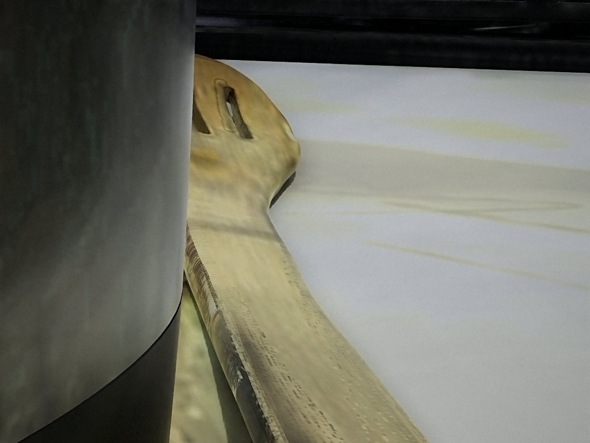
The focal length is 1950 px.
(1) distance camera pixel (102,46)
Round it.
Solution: 0.25m.
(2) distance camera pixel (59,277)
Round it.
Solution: 0.24m.
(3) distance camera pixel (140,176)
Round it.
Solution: 0.26m.
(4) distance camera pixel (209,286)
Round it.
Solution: 0.39m.
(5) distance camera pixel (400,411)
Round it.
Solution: 0.33m.
